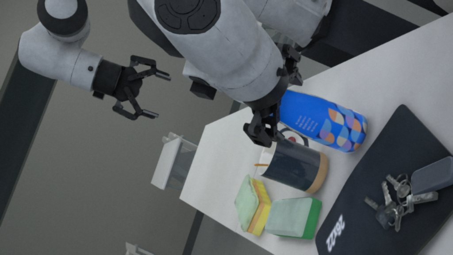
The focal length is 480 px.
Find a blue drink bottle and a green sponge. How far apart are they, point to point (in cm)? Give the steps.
Blue drink bottle: pixel (323, 113), depth ≈ 72.6 cm
Green sponge: pixel (283, 212), depth ≈ 86.5 cm
Gap in the image plane ≈ 17.8 cm
Depth gap = 86.5 - 72.6 = 13.9 cm
Straight-line distance = sqrt(gap in the image plane^2 + depth gap^2) = sqrt(17.8^2 + 13.9^2) = 22.6 cm
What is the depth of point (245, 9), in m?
0.496
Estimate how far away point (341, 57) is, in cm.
120.4
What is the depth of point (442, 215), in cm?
50.6
